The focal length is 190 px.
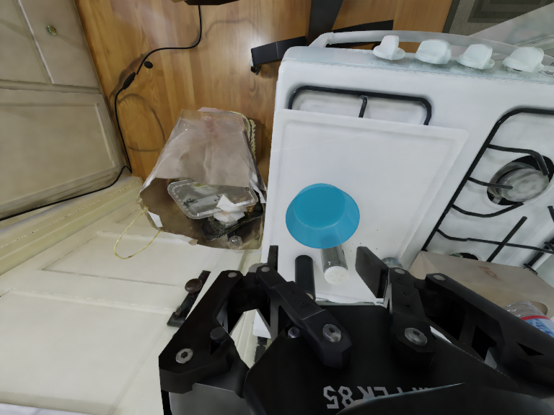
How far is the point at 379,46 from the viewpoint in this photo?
12.98 inches

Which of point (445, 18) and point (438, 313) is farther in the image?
point (445, 18)

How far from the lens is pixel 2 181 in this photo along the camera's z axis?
811 millimetres

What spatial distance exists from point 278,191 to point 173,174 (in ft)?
0.84

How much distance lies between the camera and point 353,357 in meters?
0.07

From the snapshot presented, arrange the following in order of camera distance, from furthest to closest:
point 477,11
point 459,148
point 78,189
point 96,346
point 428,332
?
1. point 78,189
2. point 477,11
3. point 96,346
4. point 459,148
5. point 428,332

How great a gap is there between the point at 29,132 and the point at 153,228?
65.9 cm

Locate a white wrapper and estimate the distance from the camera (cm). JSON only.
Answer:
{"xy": [229, 207], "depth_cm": 59.4}

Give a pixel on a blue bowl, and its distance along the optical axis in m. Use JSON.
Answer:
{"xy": [317, 210], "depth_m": 0.368}

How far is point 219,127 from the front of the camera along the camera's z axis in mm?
616

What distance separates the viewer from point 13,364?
0.53 m

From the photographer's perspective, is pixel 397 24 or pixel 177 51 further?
pixel 177 51

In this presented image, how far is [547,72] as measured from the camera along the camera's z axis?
31.6 cm

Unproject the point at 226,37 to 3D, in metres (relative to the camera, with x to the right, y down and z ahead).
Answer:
(-0.269, -0.901, 1.029)

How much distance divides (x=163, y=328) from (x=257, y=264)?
27.81 inches

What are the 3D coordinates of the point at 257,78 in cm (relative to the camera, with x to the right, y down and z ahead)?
(-10.8, -72.7, 110.0)

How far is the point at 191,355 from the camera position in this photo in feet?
0.20

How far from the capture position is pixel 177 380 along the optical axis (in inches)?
2.30

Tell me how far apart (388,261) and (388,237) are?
2.09 inches
